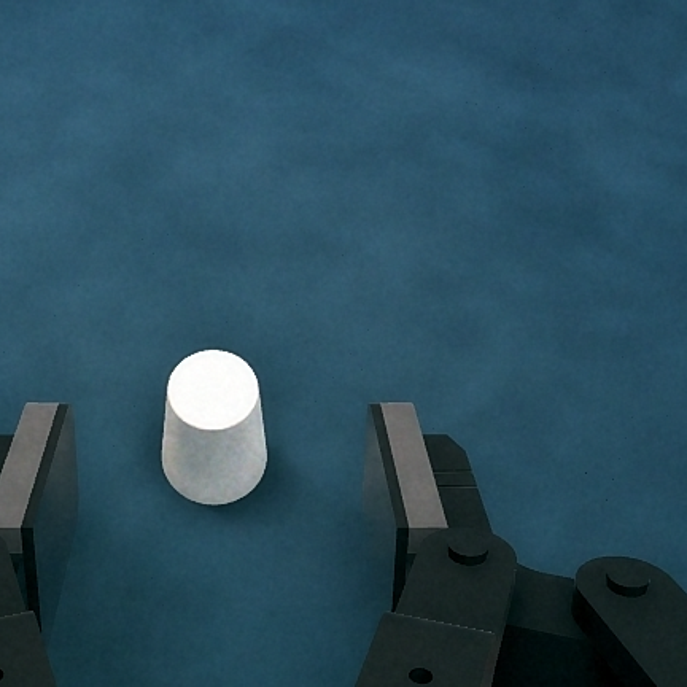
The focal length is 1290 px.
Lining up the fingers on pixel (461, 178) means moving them five centimetres right and two centimetres up.
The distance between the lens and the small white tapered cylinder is twenty-one centimetres.
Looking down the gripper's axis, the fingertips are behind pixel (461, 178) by nine centimetres.
